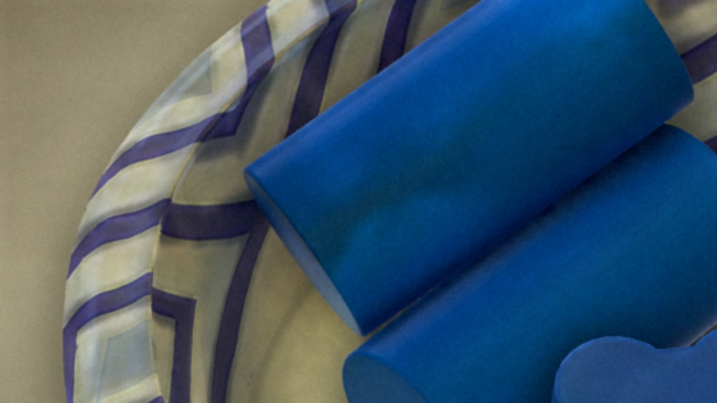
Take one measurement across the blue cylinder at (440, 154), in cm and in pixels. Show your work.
Physical size ≈ 6.1 cm
Edge pixels: (294, 259), (648, 6)
Apparent size = √((648 − 294)² + (259 − 6)²) = 435 px
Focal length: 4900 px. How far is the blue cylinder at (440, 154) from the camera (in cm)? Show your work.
Depth = focal length × physical size ÷ apparent size = 4900 × 6.1 ÷ 435 = 68.7 cm
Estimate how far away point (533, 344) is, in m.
0.687
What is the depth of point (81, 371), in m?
0.672
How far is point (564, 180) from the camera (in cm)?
69.5
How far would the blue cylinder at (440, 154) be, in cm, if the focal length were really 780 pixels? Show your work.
Depth = focal length × physical size ÷ apparent size = 780 × 6.1 ÷ 435 = 10.9 cm
